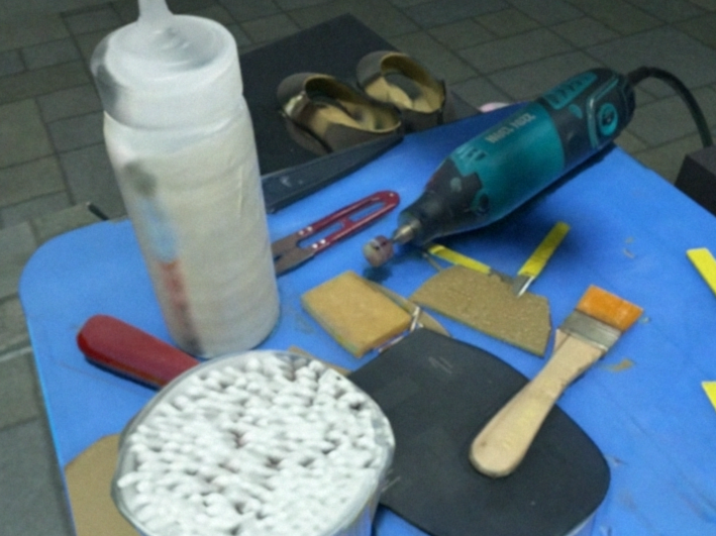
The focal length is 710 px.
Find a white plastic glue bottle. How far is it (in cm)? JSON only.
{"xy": [208, 294], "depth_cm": 34.6}
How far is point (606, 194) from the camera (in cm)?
46.9
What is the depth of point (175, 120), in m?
0.281
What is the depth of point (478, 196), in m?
0.408
